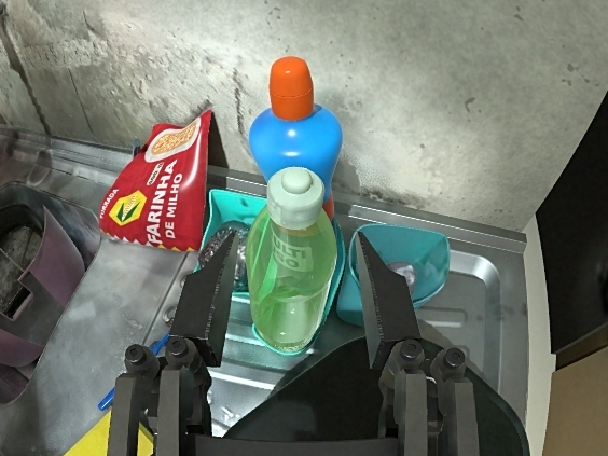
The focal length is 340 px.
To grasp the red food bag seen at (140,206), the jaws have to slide left.
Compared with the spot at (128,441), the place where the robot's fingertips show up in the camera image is higher.
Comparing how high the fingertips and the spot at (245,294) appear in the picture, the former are higher.
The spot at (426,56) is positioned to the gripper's right.
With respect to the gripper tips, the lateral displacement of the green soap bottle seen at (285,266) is 0.7 cm to the left.
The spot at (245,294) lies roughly 21.8 cm from the fingertips.
